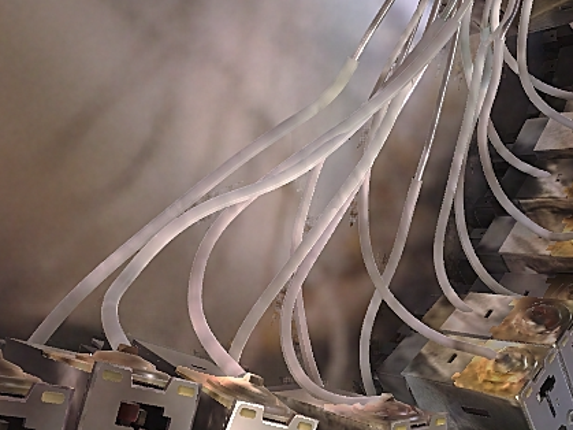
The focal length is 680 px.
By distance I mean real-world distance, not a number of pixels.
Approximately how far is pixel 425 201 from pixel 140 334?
0.13 m

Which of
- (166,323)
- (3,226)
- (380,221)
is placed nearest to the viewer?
(3,226)

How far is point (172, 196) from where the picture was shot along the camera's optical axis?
198mm

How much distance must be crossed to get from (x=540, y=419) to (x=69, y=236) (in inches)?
5.62

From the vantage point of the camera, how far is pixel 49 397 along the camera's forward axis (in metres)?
0.10

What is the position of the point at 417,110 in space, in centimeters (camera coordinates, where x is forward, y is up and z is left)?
(27.1, 4.1, -5.1)

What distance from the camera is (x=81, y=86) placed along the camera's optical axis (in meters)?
0.18

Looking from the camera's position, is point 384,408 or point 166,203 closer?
point 384,408

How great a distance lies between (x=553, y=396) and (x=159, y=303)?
11.9 cm

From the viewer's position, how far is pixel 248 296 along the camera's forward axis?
0.706ft

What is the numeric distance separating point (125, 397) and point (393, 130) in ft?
0.57

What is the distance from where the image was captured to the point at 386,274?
0.23 metres

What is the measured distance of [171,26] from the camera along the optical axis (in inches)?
7.80

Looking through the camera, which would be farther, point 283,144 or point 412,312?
point 412,312

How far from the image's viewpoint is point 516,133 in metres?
0.31

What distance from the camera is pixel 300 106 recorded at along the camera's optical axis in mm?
230

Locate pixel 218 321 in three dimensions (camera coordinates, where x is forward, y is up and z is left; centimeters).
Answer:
(20.7, -3.2, 2.1)

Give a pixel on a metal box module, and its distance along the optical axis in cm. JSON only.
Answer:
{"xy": [534, 136], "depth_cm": 29.0}
